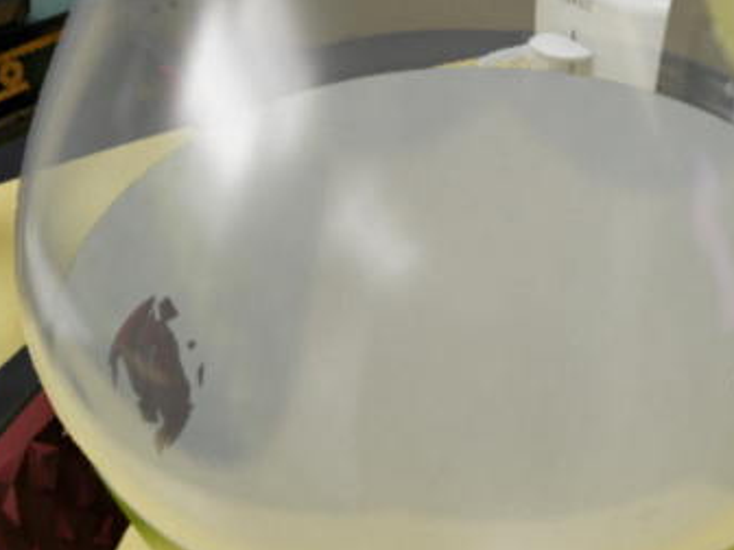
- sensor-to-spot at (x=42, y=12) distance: 22.3 cm
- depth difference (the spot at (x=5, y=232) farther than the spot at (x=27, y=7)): 29.5 cm
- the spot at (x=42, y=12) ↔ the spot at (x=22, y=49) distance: 1.9 cm
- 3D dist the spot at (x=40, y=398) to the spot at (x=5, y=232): 52.1 cm
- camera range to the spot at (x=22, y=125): 23.2 cm
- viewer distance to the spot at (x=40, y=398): 5.1 cm
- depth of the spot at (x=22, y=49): 21.4 cm
